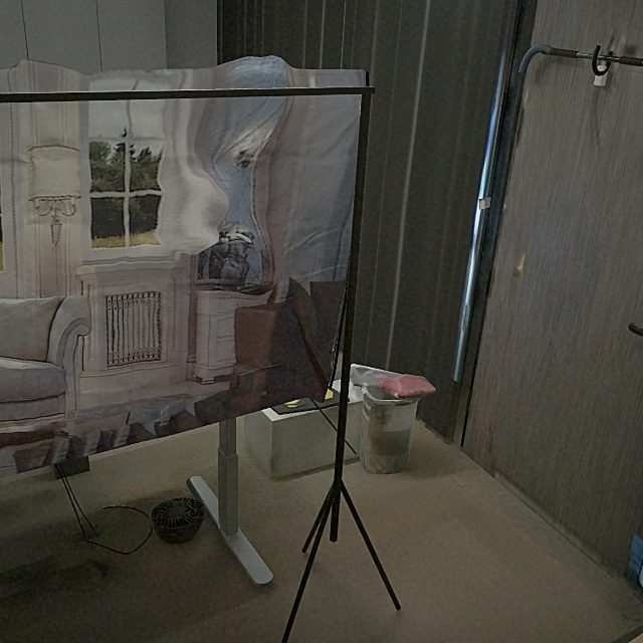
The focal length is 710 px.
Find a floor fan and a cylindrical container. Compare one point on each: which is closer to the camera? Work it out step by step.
Floor fan: pixel (190, 511), depth ≈ 267.1 cm
Cylindrical container: pixel (387, 438), depth ≈ 300.8 cm
Depths: 267.1 < 300.8
Answer: floor fan
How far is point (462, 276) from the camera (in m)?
2.999
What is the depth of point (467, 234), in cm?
292.8
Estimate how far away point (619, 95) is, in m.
2.248
